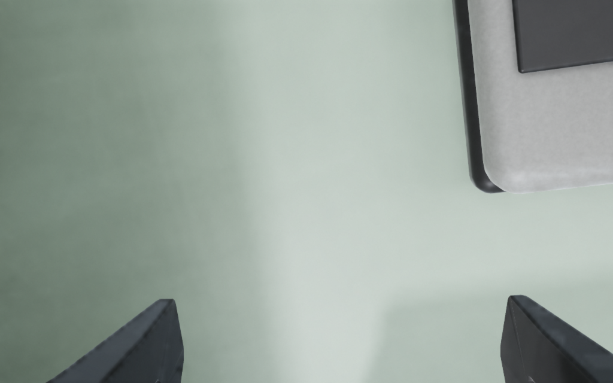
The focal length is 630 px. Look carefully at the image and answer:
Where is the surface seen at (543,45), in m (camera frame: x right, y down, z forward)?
(0.254, -0.156, 0.676)

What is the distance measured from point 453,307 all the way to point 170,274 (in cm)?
42.7

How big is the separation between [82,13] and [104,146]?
19.6 cm

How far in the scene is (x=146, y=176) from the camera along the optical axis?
95.1 cm

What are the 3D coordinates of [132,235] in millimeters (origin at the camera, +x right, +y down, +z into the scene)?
(-265, 67, 966)

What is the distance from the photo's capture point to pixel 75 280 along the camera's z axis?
38.80 inches

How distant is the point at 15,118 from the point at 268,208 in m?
0.409

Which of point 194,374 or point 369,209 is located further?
point 194,374

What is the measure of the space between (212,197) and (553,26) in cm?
52.0

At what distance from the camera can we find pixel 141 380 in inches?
3.71

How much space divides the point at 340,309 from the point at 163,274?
0.276m

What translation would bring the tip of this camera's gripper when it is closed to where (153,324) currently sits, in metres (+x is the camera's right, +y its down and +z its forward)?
(-0.030, -0.003, -0.016)

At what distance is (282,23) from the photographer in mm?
900

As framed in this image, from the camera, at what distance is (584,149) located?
2.273 feet

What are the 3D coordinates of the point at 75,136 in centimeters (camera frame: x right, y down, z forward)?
(-34.8, -8.3, 95.4)

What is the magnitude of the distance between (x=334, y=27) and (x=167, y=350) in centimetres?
82.8

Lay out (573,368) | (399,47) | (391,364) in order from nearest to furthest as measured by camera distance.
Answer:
(573,368)
(399,47)
(391,364)

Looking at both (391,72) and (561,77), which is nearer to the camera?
(561,77)

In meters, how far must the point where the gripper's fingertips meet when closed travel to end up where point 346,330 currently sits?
0.856

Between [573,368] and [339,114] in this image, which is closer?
[573,368]

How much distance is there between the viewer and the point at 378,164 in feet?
2.993

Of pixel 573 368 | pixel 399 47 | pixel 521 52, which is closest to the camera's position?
pixel 573 368

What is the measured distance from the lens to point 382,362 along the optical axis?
3.120 ft

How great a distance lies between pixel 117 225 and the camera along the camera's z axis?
96.6 centimetres

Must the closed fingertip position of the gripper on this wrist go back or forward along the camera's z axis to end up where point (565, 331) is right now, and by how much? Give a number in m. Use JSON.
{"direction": "back", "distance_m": 0.023}

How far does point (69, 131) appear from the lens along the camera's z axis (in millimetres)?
954

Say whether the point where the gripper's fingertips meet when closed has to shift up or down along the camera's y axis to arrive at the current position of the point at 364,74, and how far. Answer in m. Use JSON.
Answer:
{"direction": "up", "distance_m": 0.190}
